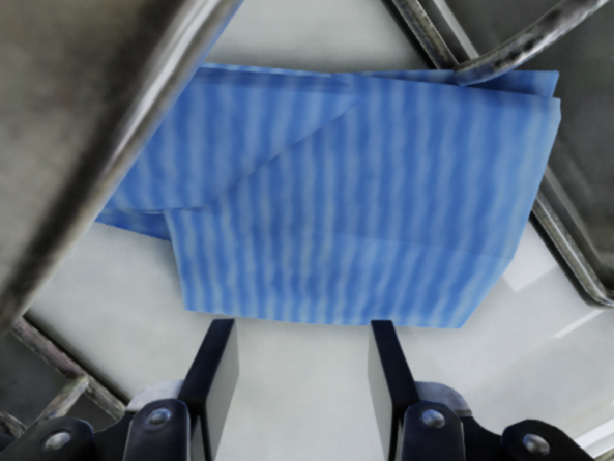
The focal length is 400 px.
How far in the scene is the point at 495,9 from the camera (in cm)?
13.7

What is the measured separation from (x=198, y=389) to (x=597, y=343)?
0.153 metres

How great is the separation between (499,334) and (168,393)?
0.127 meters

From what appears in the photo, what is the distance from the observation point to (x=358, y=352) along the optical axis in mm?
162

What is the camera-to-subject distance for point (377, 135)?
0.378 ft

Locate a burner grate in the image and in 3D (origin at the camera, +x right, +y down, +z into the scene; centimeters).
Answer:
(475, 74), at (4.5, -4.2, 10.5)

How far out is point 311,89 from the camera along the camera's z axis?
112mm

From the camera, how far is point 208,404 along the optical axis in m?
0.096

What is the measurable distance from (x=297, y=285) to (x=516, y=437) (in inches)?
3.11

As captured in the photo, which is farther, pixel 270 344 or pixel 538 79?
pixel 270 344

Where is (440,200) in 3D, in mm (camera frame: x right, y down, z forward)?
(41, -9, 119)

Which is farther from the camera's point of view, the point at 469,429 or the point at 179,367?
the point at 179,367

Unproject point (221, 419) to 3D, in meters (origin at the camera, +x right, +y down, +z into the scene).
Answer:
(-0.023, 0.051, 0.108)

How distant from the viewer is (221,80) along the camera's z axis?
10.9 centimetres

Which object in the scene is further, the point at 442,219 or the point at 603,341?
the point at 603,341

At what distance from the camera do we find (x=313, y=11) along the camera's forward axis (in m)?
0.123

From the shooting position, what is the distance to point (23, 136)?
0.020 m

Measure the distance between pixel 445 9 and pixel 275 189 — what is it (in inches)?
3.24
